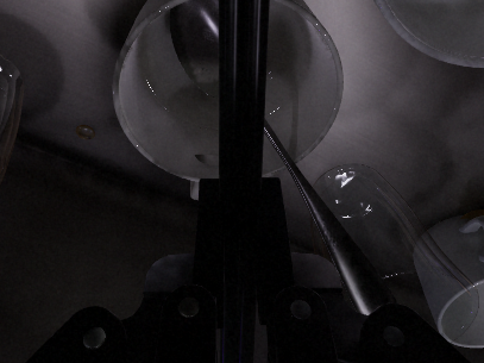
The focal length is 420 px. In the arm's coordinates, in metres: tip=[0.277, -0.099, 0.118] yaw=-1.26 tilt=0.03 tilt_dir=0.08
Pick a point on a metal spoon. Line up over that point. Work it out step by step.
Metal spoon: pixel (368, 285)
Where the gripper would land: (232, 39)
Error right in the picture ≈ 0.069 m
Error up in the picture ≈ -0.093 m
Picture right, in the arm's axes = (cos(yaw), sin(yaw)) = (cos(-1.26), sin(-1.26)) = (0.306, -0.952)
Picture up, in the arm's axes = (-sin(yaw), cos(yaw)) = (0.952, 0.306)
Move = error right × picture right + error up × picture up = 0.069 × (0.306, -0.952) + (-0.093) × (0.952, 0.306) = (-0.067, -0.094) m
Target = tip + move = (0.277, -0.099) + (-0.067, -0.094) = (0.210, -0.193) m
Distance to move = √((-0.067)² + (-0.094)²) = 0.115 m
Lined up before moving (within 0.02 m)? 0.115 ≥ 0.02, so no
